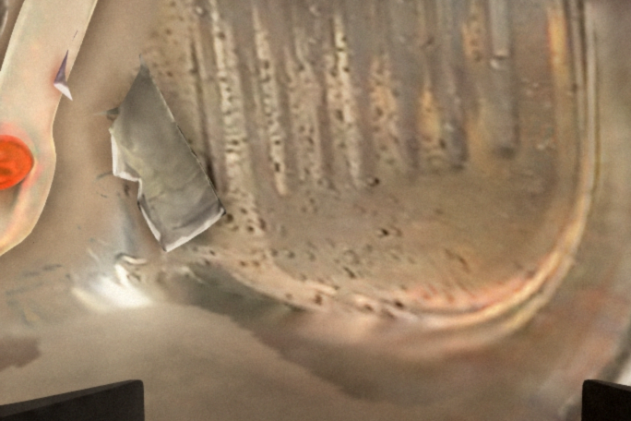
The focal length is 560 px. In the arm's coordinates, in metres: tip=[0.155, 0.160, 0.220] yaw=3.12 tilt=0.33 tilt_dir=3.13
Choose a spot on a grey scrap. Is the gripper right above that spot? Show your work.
Grey scrap: at (148, 162)
Where the gripper would land: (237, 219)
Gap right in the picture ≈ -0.045 m
Gap up in the picture ≈ 0.032 m
Picture right, in the arm's axes = (cos(yaw), sin(yaw)) = (cos(3.12), sin(3.12)) = (-1.000, 0.022)
Picture up, in the arm's axes = (-sin(yaw), cos(yaw)) = (-0.022, -1.000)
Move = gap right × picture right + gap up × picture up = -0.045 × (-1.000, 0.022) + 0.032 × (-0.022, -1.000) = (0.044, -0.033) m
Goal = tip + move = (0.155, 0.160) + (0.044, -0.033) = (0.199, 0.127) m
Distance to move = √(0.044² + (-0.033)²) = 0.055 m
Lined up (within 0.02 m)? 0.055 ≥ 0.02, so no
